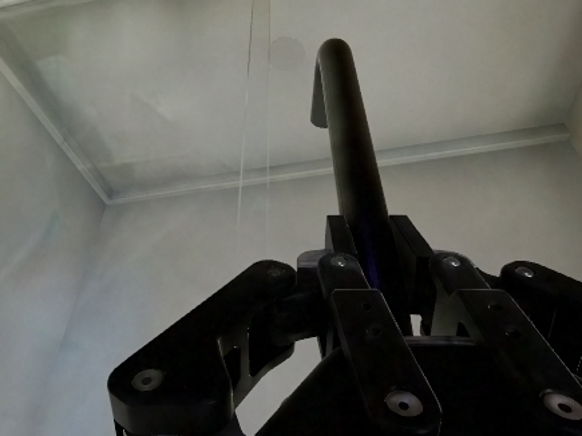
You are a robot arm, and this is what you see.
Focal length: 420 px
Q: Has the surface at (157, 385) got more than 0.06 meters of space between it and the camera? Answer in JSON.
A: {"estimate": true}
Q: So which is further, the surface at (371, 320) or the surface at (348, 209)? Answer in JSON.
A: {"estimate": "surface at (348, 209)"}
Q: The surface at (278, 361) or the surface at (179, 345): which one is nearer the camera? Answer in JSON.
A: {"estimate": "surface at (179, 345)"}
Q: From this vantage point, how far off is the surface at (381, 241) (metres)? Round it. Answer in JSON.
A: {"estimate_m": 0.15}
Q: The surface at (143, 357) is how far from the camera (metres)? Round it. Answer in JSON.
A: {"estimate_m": 0.09}
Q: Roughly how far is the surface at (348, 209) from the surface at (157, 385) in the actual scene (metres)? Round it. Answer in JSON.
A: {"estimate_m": 0.10}
